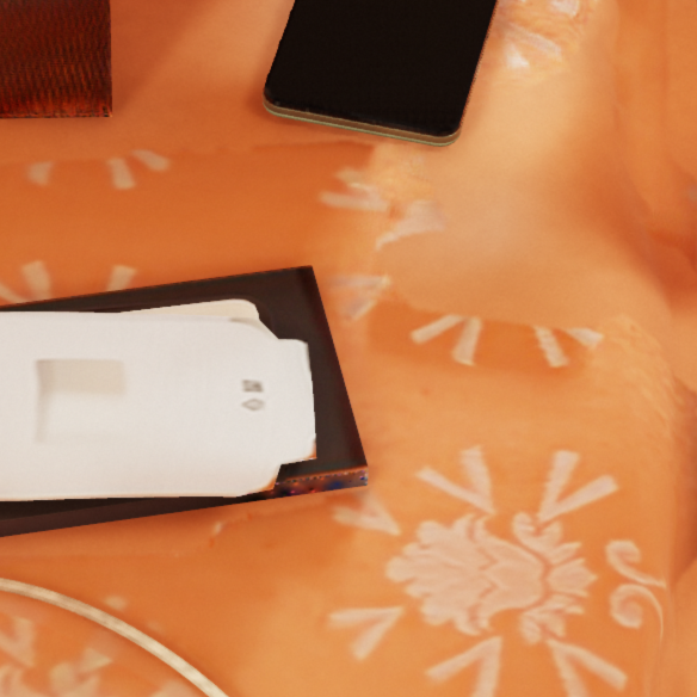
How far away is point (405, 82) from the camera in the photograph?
47.34 inches

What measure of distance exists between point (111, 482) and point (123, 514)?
0.020 metres

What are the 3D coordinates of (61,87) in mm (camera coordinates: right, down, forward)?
(-102, -92, 1187)

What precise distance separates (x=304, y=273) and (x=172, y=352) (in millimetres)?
65

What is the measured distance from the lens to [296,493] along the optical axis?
1.087 metres

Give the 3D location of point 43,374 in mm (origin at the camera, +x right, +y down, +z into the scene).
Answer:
(-99, 8, 1089)

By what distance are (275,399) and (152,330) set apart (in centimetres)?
5.3

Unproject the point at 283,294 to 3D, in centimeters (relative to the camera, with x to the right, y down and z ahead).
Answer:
(-2.2, -1.8, 113.4)

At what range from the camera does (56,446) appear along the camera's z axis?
3.505 feet

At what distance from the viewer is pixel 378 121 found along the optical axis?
1190mm

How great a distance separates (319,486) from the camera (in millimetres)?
1086

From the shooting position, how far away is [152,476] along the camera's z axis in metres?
1.062

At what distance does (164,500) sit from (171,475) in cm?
1.6

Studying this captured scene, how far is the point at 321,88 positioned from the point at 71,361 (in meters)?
0.164

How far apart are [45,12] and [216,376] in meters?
0.156

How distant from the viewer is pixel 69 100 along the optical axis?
1192 mm

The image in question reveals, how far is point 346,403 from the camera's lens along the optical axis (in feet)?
3.619

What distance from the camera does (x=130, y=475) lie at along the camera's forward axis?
3.483ft
